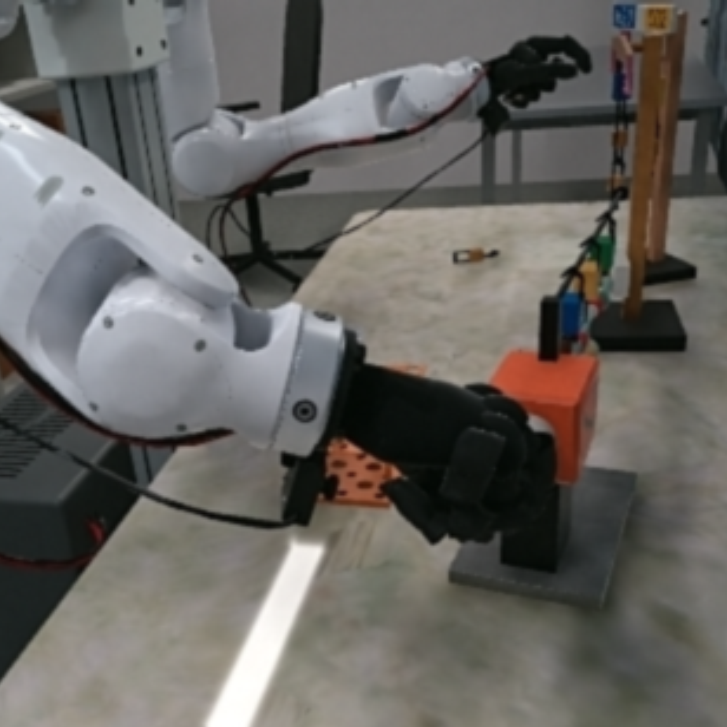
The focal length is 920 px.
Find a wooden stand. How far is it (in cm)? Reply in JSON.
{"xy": [633, 319], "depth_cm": 115.6}
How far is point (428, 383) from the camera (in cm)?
50.5
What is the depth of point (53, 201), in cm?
47.2
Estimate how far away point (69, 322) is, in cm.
52.4
